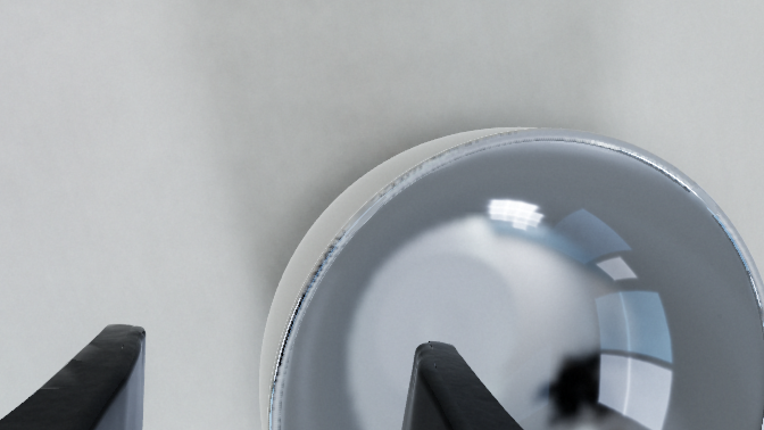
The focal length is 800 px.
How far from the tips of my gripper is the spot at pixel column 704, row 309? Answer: 152 millimeters
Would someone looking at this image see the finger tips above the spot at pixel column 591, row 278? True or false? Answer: False
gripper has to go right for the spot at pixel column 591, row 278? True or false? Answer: True
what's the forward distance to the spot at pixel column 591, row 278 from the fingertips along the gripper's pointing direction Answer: 112 millimeters
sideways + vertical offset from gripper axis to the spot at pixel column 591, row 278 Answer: Right 91 millimeters, down 42 millimeters
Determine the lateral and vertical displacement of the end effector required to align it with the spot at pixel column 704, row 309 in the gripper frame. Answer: Right 115 millimeters, down 40 millimeters
